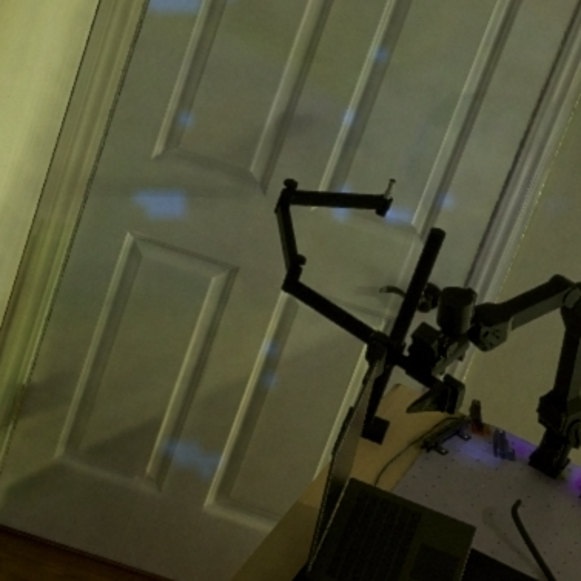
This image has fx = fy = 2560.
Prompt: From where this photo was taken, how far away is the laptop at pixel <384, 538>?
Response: ~14 ft

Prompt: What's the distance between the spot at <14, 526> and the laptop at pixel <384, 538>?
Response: ~6 ft

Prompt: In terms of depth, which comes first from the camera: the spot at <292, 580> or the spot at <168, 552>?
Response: the spot at <292, 580>

